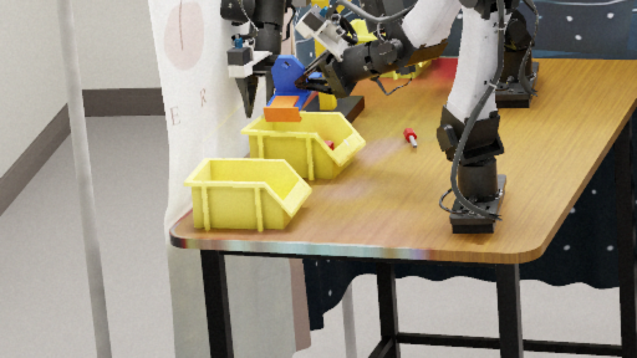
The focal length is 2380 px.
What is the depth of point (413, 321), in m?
5.225
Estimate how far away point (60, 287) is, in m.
5.581
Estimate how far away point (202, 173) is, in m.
3.759
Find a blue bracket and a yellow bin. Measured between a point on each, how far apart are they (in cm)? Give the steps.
Blue bracket: pixel (279, 102), depth ≈ 386.8 cm
Yellow bin: pixel (278, 185), depth ≈ 378.0 cm
Offset across the image ≈ 13.5 cm
Depth offset = 386.8 - 378.0 = 8.8 cm
Distance = √(offset across the image² + depth offset²) = √(13.5² + 8.8²) = 16.1 cm
